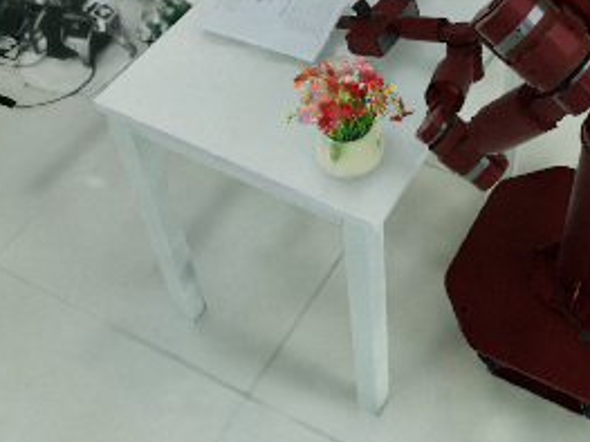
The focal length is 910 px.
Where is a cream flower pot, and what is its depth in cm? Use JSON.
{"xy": [344, 149], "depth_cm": 151.0}
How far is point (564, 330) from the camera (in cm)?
193.2
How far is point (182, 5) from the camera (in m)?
2.775
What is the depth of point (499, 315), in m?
1.960
